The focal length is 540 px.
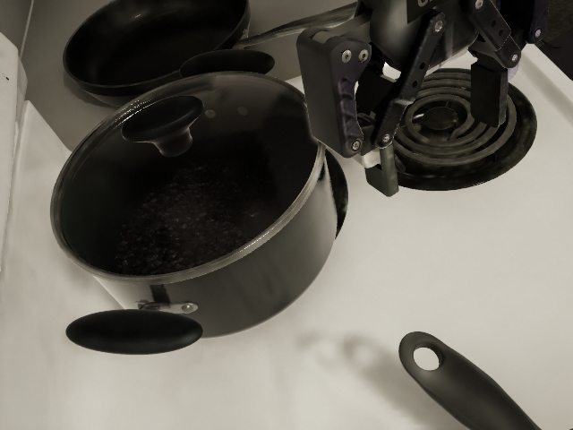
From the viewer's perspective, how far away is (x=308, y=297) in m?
0.478

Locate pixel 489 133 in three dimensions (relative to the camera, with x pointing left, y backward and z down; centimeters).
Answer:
(-20.1, -53.5, -8.1)

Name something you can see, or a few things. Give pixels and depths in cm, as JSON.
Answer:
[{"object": "cookware", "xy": [189, 205], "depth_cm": 38.6}, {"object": "small black frying pan", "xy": [462, 377], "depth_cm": 32.0}]

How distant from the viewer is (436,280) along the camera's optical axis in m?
0.460

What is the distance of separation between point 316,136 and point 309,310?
0.756 feet

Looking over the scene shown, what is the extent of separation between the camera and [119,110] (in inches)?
19.87

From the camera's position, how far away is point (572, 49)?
0.854 meters

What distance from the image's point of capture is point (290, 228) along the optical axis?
0.391m

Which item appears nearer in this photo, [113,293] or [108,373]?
[113,293]

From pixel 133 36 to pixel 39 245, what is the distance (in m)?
0.443

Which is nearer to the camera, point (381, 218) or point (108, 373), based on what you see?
point (108, 373)

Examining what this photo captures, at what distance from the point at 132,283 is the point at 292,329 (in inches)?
5.95

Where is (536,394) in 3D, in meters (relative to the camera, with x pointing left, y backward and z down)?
(-0.178, -0.385, 0.128)

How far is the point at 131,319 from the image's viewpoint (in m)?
0.359

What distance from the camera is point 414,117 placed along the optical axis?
640mm

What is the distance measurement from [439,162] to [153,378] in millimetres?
330

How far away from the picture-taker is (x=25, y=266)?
480mm
